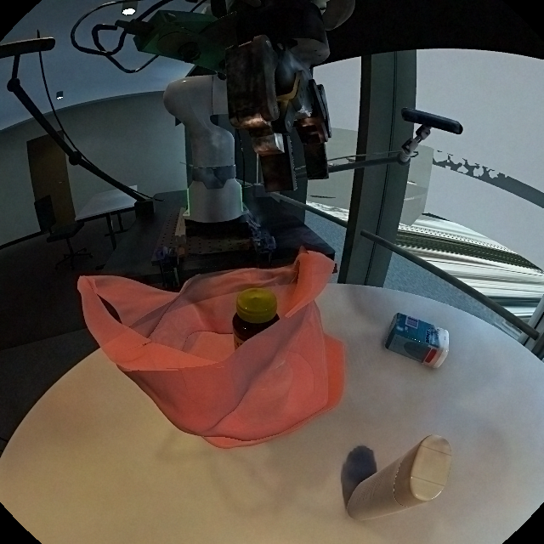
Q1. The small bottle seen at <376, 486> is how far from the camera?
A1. 11.5 centimetres

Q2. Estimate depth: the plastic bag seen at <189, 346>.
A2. 30.4 centimetres

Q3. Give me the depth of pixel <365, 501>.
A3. 11.6 centimetres

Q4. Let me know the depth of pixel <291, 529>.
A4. 12.6 centimetres

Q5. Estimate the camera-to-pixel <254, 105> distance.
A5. 11.2 centimetres

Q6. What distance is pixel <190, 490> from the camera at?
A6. 15.3 centimetres

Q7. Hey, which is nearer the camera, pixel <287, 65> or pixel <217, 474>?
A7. Pixel <287, 65>

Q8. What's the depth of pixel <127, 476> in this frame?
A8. 14.9 centimetres

